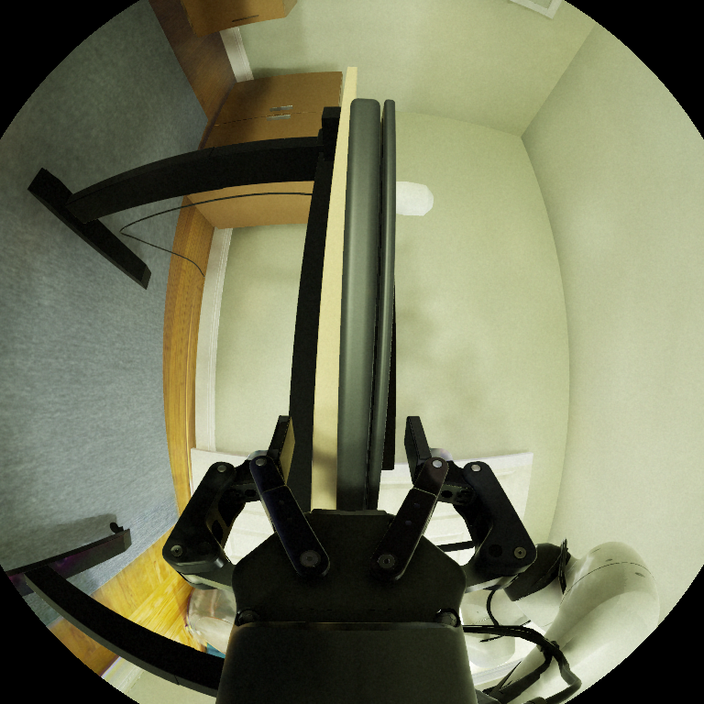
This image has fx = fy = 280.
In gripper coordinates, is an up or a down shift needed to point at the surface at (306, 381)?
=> down
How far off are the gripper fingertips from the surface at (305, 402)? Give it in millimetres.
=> 173
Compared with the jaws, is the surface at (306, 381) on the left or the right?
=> left
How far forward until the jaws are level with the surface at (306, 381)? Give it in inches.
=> 6.2
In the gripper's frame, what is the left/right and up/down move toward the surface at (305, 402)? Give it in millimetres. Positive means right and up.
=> (-54, -80)
